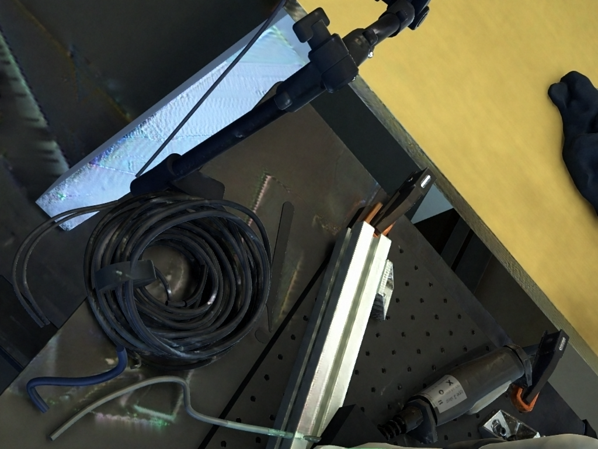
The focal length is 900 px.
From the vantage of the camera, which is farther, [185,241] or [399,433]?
[399,433]

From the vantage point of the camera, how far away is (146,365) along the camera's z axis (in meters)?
0.762

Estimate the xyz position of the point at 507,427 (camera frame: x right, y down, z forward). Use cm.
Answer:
(22.6, 21.9, 97.9)

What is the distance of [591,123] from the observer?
1.219 metres

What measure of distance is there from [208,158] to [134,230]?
0.298 feet

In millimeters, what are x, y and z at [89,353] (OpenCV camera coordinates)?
(-170, 105, 734)

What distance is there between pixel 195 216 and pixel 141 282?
0.072 meters

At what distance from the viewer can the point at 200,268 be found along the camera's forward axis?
32.40 inches

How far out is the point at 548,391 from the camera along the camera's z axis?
107.0cm

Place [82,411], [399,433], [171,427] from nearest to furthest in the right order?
1. [82,411]
2. [171,427]
3. [399,433]

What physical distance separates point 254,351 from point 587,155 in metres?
0.597

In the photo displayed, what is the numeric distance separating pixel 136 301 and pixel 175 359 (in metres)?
0.059

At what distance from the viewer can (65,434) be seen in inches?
27.69

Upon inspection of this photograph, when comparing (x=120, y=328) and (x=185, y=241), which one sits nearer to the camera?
(x=120, y=328)

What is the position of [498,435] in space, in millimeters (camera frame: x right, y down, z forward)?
(213, 226, 965)

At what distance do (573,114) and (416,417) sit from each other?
0.559m

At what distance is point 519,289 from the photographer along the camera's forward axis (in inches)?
64.63

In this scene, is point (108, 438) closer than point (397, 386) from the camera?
Yes

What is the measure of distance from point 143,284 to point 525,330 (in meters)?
0.970

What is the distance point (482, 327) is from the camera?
103.3cm

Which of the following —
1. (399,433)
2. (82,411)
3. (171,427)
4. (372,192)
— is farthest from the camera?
(372,192)

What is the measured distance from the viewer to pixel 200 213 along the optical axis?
0.767m

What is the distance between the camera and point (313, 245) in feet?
2.996
